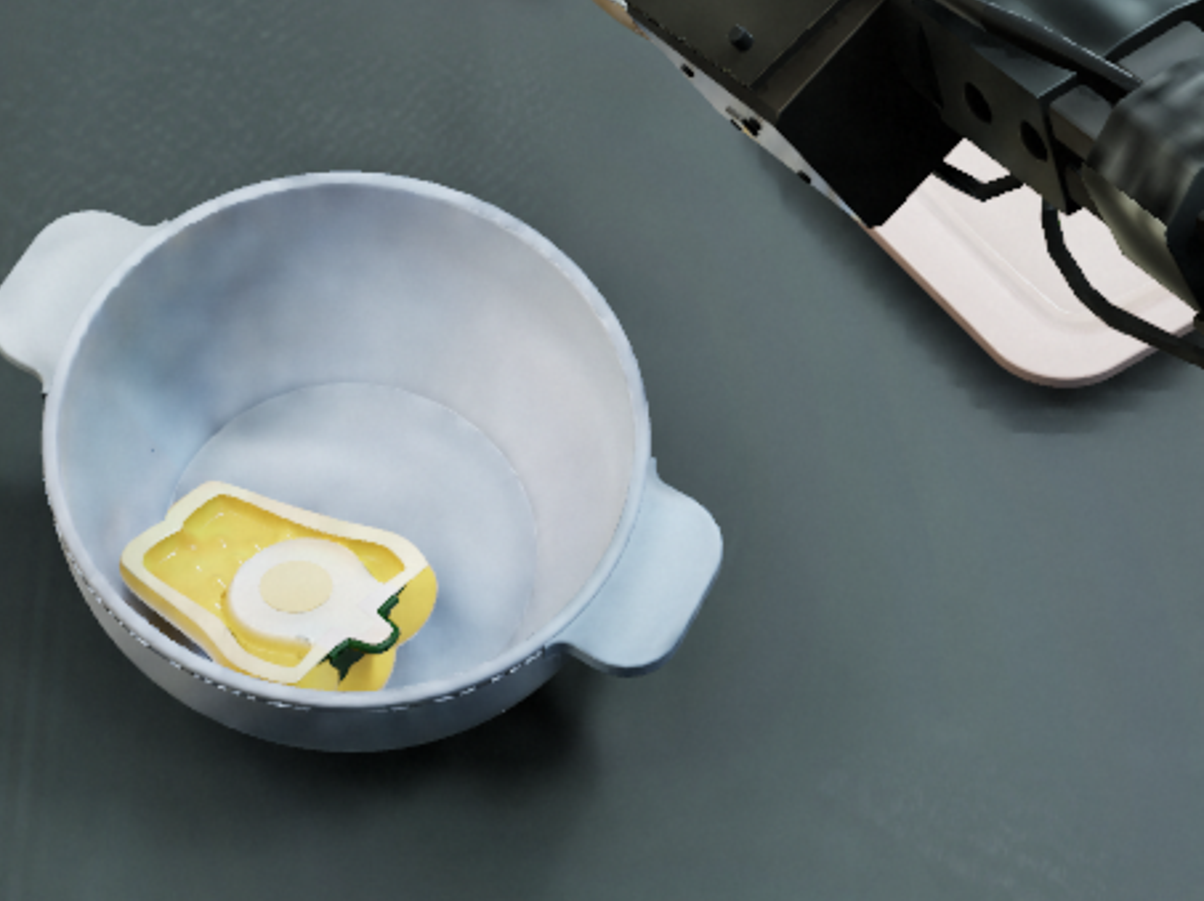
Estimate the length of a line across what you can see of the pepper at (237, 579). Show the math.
True size ≈ 6.1 cm
Edge pixels: (125, 546), (415, 632)
Size in the image = √((415 − 125)² + (632 − 546)²) = 302 px
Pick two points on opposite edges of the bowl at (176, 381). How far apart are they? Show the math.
True size ≈ 12.1 cm
Edge pixels: (58, 538), (634, 358)
Size in the image = √((634 − 58)² + (538 − 358)²) = 603 px
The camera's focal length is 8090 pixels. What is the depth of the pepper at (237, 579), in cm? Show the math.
Distance from the camera = focal length × true size ÷ size in the image = 8090 × 6.1 ÷ 302 = 163.4 cm
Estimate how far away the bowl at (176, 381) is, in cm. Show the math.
Distance from the camera = focal length × true size ÷ size in the image = 8090 × 12.1 ÷ 603 = 162.3 cm
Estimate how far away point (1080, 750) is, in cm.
163.2
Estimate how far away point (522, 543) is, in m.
1.652
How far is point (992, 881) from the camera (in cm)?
161.9
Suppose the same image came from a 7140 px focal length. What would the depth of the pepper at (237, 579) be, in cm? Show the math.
Distance from the camera = focal length × true size ÷ size in the image = 7140 × 6.1 ÷ 302 = 144.2 cm
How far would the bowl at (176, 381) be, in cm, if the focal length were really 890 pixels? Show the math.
Distance from the camera = focal length × true size ÷ size in the image = 890 × 12.1 ÷ 603 = 17.9 cm
